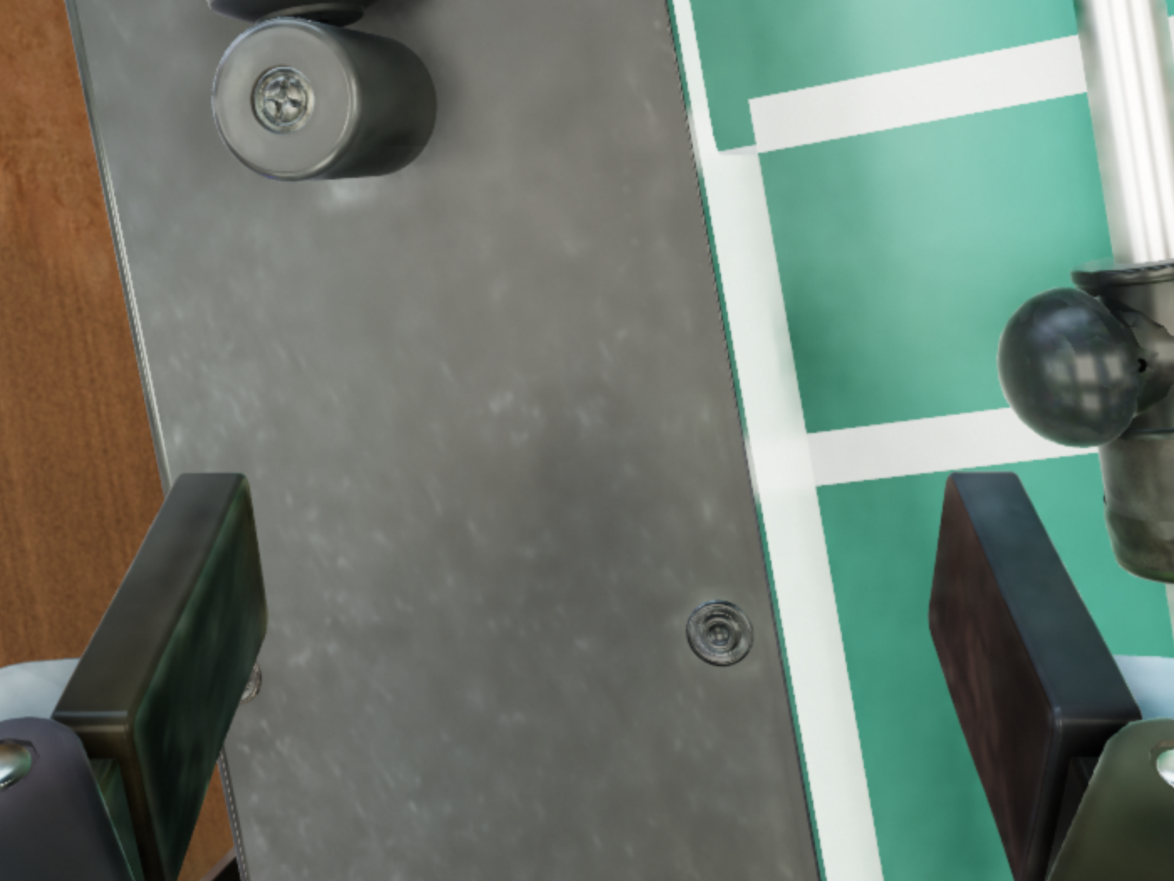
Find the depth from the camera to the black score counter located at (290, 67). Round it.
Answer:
20 cm
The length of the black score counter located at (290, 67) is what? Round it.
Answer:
4 cm
